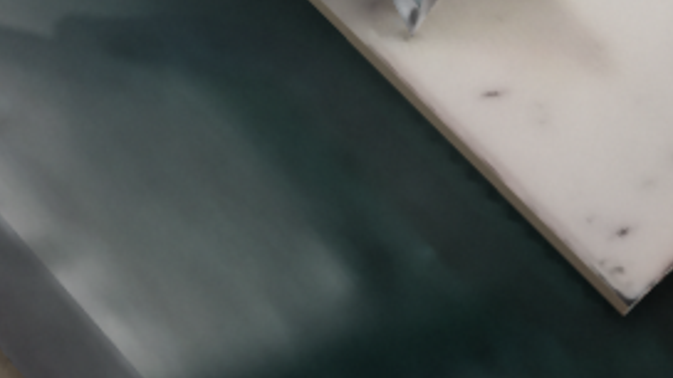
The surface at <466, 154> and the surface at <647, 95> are 14.1 cm apart.
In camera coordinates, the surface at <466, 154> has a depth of 101.1 cm.
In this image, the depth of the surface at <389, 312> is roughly 97.5 cm.
